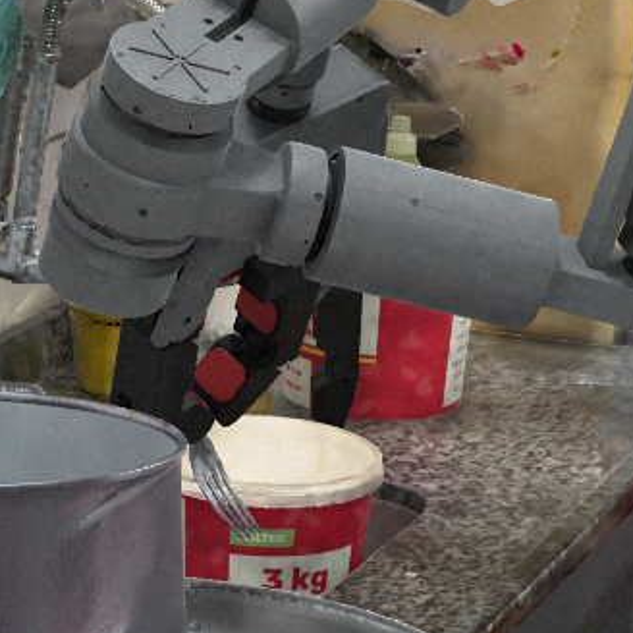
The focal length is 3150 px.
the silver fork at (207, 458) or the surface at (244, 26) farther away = silver fork at (207, 458)
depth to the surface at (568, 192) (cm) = 292
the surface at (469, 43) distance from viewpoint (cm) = 292
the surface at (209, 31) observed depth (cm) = 166
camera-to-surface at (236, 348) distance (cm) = 215
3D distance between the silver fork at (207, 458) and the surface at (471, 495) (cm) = 36
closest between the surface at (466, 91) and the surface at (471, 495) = surface at (471, 495)
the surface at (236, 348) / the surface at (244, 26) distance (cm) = 51
